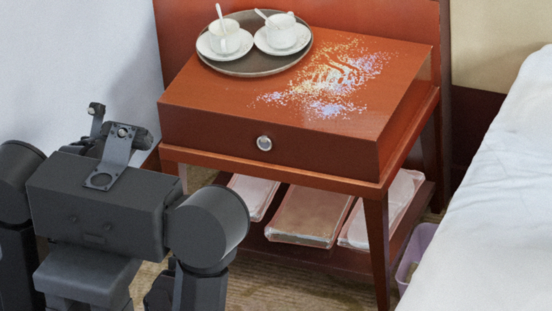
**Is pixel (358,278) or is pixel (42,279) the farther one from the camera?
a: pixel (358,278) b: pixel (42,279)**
a

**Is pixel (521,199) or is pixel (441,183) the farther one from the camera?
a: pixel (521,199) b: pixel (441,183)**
b

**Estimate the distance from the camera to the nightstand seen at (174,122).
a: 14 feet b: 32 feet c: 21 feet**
a

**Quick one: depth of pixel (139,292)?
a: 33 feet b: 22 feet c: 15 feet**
c

